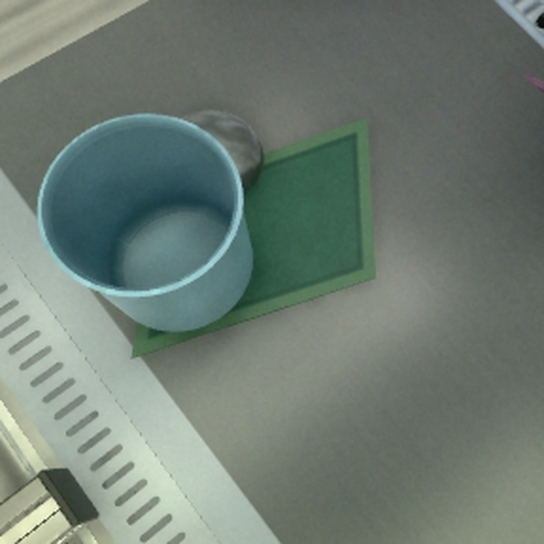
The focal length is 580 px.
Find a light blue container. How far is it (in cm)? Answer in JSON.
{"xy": [108, 223], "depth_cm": 30.7}
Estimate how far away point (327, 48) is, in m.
0.39
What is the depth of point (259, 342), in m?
0.33
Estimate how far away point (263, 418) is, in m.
0.31
